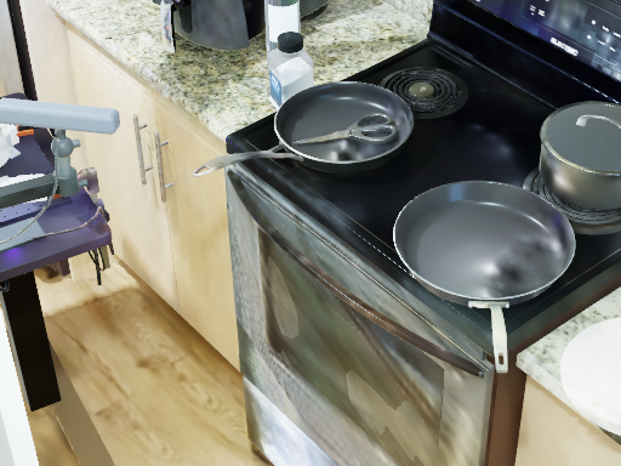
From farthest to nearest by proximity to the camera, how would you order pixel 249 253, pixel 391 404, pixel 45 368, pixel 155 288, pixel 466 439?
pixel 155 288
pixel 45 368
pixel 249 253
pixel 391 404
pixel 466 439

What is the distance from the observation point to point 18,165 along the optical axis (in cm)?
273.5

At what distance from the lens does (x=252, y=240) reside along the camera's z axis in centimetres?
263.2

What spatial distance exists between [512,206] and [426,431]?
0.454 m

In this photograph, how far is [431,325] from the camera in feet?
7.266

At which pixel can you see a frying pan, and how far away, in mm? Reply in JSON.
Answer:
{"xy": [303, 108], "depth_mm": 2574}

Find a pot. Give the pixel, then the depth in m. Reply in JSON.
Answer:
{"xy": [588, 186], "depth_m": 2.285}

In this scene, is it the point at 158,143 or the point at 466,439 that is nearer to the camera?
the point at 466,439

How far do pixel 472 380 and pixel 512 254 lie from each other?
23.5 cm

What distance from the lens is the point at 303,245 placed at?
2.464m

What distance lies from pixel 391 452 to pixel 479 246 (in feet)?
1.728

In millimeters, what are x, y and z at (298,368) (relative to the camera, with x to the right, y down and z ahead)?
(-25, 291, 2719)

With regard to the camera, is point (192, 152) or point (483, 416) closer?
point (483, 416)

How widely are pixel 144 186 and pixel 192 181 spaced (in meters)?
0.282

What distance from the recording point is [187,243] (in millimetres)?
3133

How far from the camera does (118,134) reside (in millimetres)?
3190

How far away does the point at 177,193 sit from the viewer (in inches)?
120.09

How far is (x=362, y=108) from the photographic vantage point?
2.581 metres

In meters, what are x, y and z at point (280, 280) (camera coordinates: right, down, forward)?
(-0.061, 0.099, 2.605)
